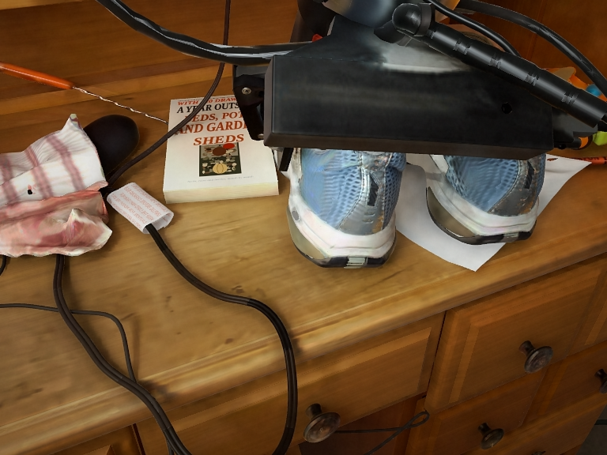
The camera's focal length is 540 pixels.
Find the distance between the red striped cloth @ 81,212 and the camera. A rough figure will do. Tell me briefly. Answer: Estimated at 43 centimetres.
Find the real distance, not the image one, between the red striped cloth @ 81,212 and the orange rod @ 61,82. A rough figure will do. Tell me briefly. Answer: I get 22 centimetres.
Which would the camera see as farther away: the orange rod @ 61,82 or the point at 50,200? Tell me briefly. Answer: The orange rod @ 61,82 is further away.
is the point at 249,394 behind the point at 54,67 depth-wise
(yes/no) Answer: no
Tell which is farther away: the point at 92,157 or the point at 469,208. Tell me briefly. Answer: The point at 92,157 lies farther out.
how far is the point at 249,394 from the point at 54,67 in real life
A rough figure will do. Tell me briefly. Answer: Estimated: 51 centimetres.
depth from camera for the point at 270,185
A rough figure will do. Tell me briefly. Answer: The camera is 50 centimetres from the point at 270,185.
